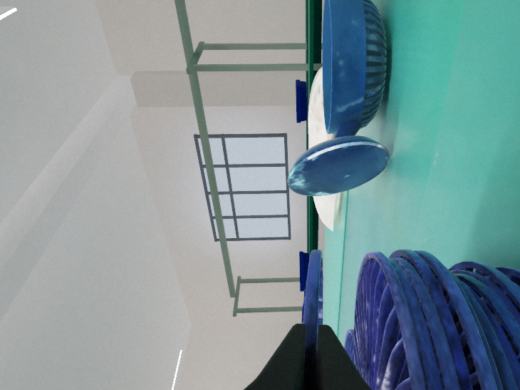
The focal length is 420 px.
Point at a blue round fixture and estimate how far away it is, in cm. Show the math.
Pixel: (341, 165)
Endpoints: (333, 193), (373, 3)
Size in pixels = sqrt((373 - 333)^2 + (193 - 3)^2) = 194 px
Real size ≈ 18.8 cm
Distance from the camera = focal length * real size / size in pixels = 420 * 18.8 / 194 = 40.7 cm
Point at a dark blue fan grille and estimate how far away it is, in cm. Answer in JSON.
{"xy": [415, 261], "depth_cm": 15.7}
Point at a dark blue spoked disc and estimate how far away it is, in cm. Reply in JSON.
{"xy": [370, 363], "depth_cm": 17.3}
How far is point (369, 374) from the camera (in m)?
0.177
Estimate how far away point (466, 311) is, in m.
0.126
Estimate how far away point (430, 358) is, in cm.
12.0
